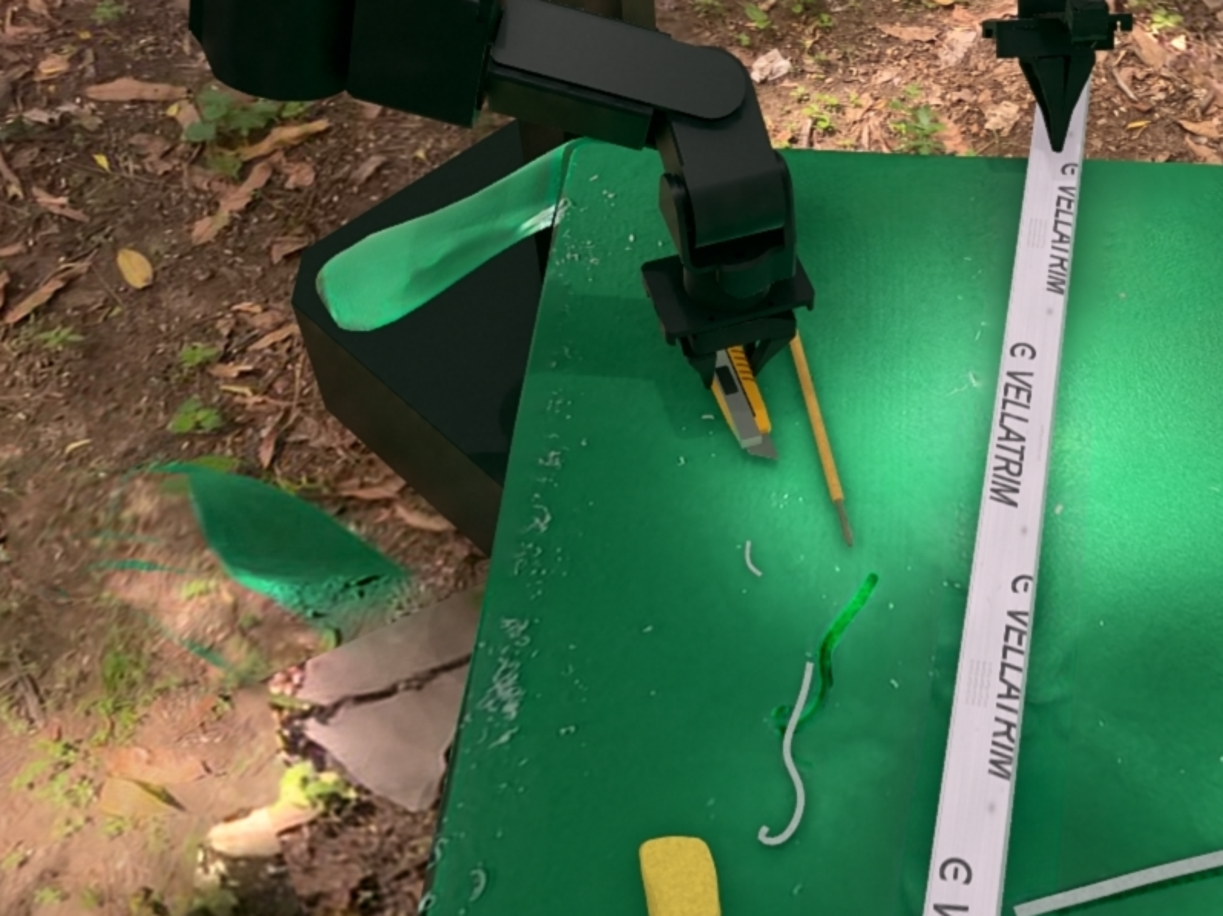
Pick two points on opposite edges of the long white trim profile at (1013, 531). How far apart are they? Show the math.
True size ≈ 4.1 cm
Endpoints: (977, 526), (1042, 535)
Apparent size = √((1042 - 977)² + (535 - 526)²) = 66 px
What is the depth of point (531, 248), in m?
2.011
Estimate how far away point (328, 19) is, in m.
0.939
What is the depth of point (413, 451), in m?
1.943
